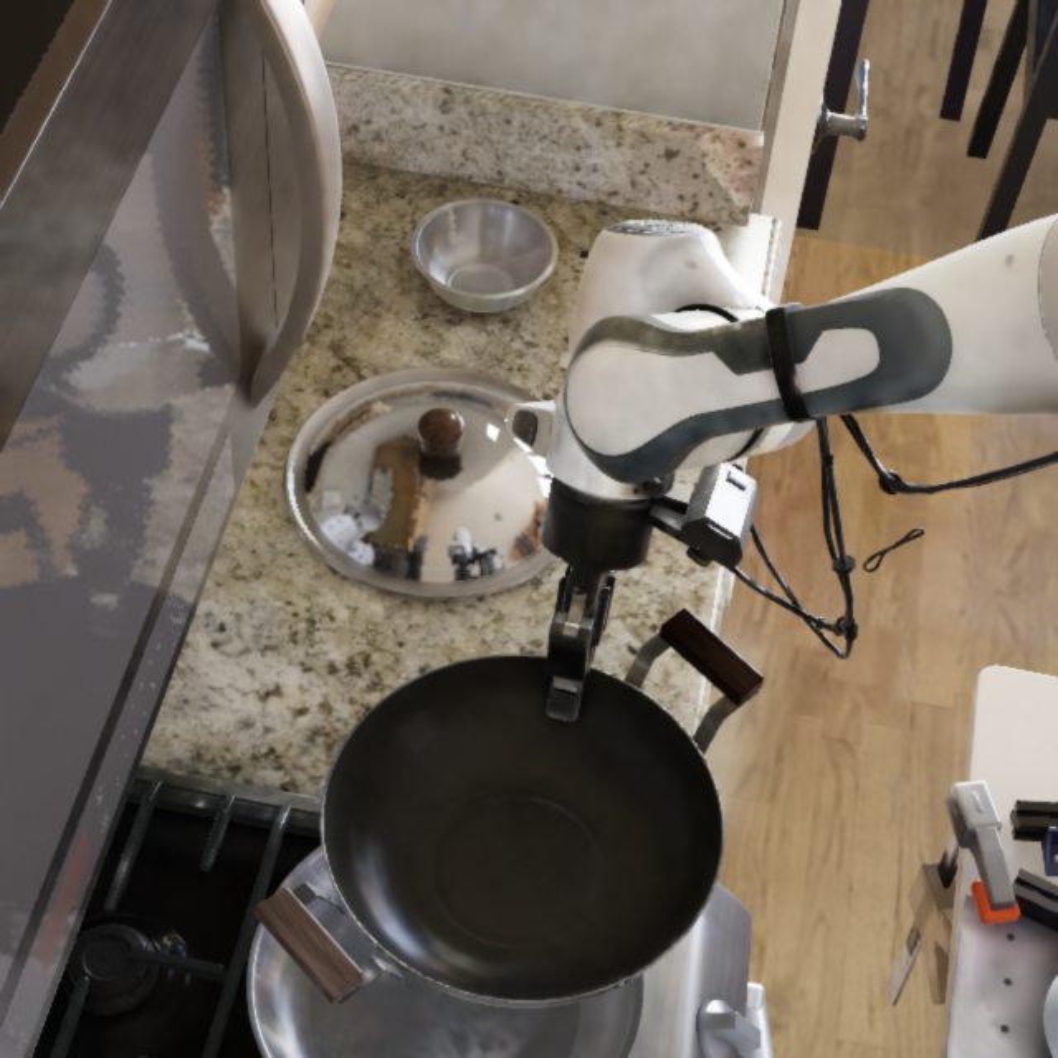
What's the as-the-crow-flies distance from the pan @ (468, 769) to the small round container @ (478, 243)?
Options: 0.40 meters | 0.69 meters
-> 0.69 meters
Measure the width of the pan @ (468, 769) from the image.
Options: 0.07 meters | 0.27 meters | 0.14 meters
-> 0.27 meters
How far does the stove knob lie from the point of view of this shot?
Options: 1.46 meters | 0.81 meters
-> 1.46 meters
